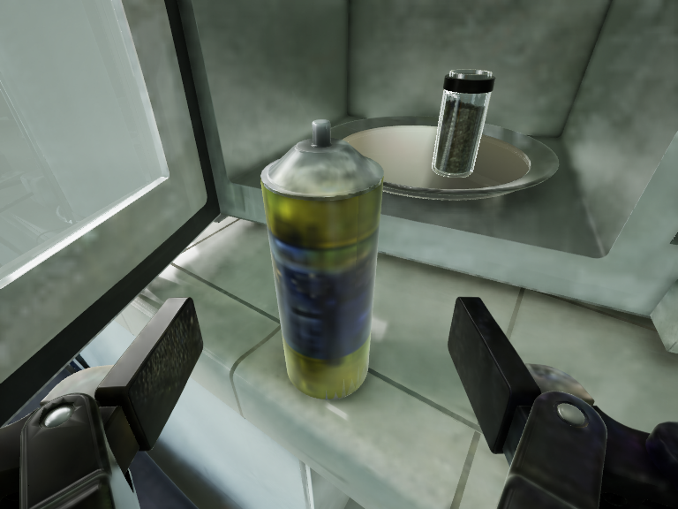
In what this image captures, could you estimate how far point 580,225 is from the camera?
29.5cm

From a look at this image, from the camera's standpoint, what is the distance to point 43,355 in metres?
0.20

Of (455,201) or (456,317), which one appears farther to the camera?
(455,201)

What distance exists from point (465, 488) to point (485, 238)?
0.590 ft

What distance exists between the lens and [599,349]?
0.831ft

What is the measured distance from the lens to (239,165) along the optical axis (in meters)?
0.38

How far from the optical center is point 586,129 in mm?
381

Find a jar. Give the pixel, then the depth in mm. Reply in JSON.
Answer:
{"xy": [462, 155], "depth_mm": 332}

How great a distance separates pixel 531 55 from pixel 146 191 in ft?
1.67

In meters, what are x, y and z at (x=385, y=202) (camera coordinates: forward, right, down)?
(0.329, 0.045, -0.050)

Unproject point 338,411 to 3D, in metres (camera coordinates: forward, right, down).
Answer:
(0.210, 0.000, 0.097)

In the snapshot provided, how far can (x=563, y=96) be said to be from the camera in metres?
0.47

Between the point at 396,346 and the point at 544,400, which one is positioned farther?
the point at 396,346

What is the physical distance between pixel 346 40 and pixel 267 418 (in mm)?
551

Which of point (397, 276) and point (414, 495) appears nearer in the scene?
point (414, 495)

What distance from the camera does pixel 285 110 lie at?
1.422ft

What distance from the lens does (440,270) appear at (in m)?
0.33

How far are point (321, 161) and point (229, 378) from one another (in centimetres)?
17.4
